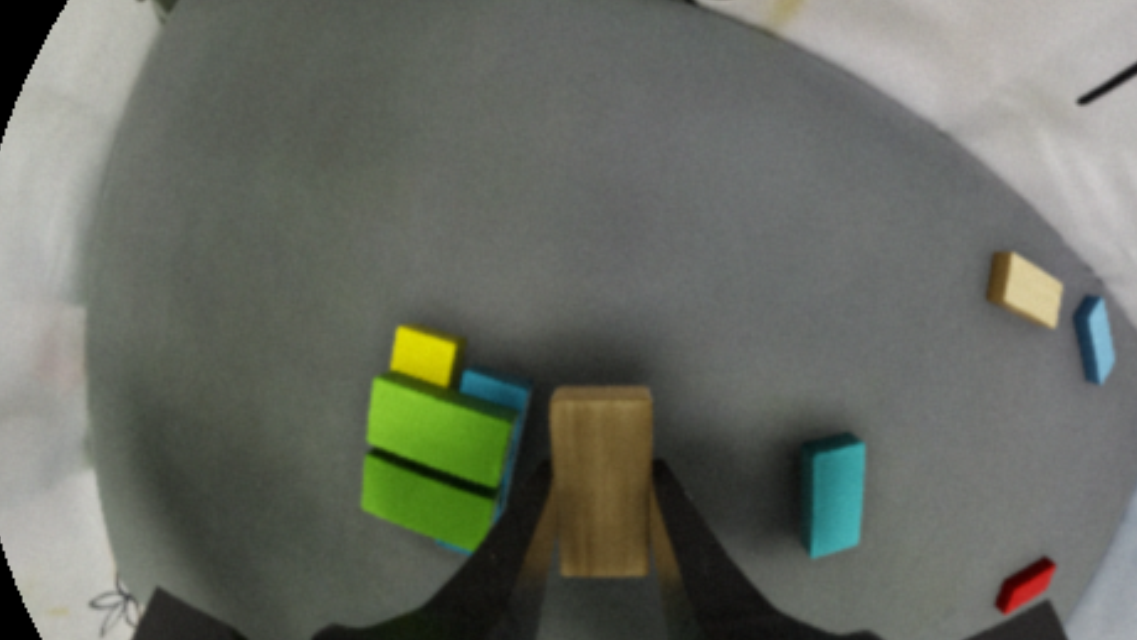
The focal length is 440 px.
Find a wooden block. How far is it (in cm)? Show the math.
Location: (619, 530)
Endpoints: (553, 480), (651, 480)
Span in the image = 651 - 553 = 98 px
True span ≈ 2.6 cm
Distance from the camera = focal length · true span / span in the image = 440 · 2.6 / 98 = 11.7 cm
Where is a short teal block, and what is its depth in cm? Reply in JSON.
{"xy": [841, 507], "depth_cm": 17.1}
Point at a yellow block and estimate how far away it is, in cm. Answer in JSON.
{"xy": [426, 342], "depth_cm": 16.0}
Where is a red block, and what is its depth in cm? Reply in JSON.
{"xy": [1014, 589], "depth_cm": 18.8}
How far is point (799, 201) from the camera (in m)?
0.167
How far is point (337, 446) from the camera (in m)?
0.184
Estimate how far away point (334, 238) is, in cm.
16.9
